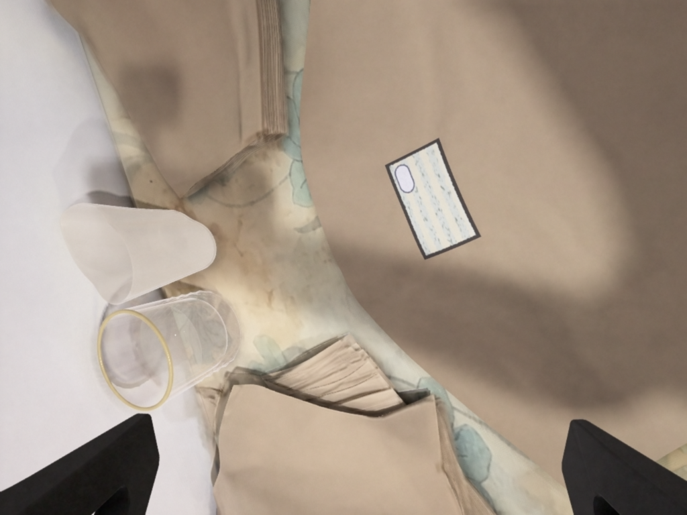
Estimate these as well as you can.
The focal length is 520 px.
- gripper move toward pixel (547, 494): 14.6 cm to the right; 24.4 cm down; 20.4 cm forward
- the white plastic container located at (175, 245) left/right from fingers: 16.0 cm to the left
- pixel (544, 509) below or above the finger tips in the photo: Below
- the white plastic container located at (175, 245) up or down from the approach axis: Down
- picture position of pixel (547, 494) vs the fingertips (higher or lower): Lower
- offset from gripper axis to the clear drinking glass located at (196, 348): 14.0 cm to the left; 17.3 cm down
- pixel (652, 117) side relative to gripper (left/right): Right
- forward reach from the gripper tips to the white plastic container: 32.3 cm
